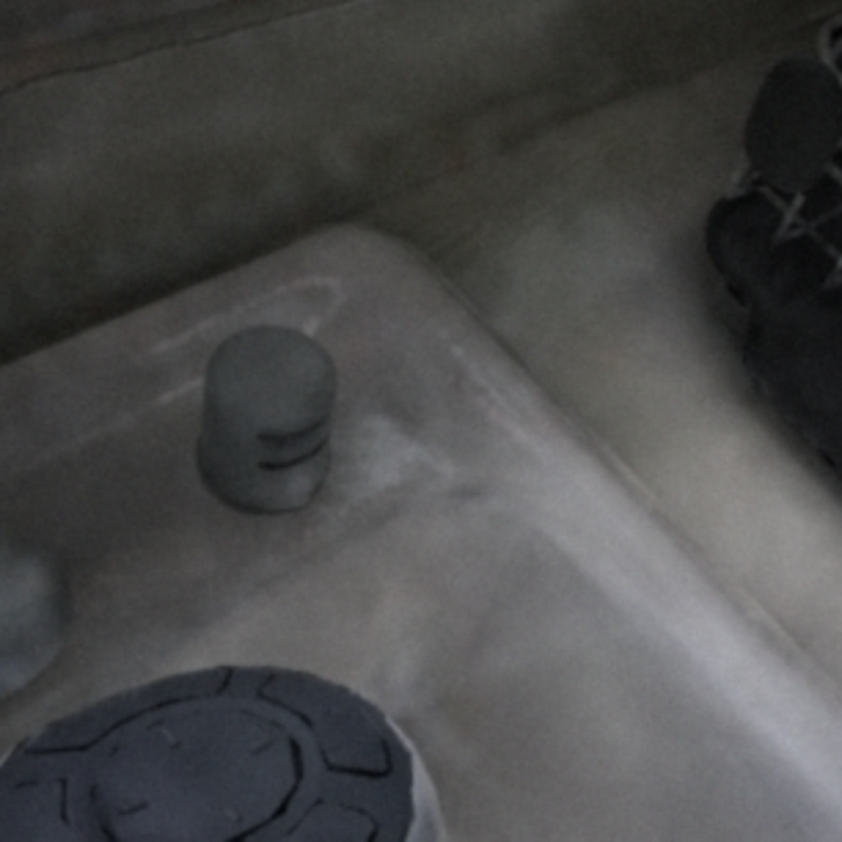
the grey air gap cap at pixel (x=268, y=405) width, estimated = 1.6 inches
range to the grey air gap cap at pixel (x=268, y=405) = 11.5 inches
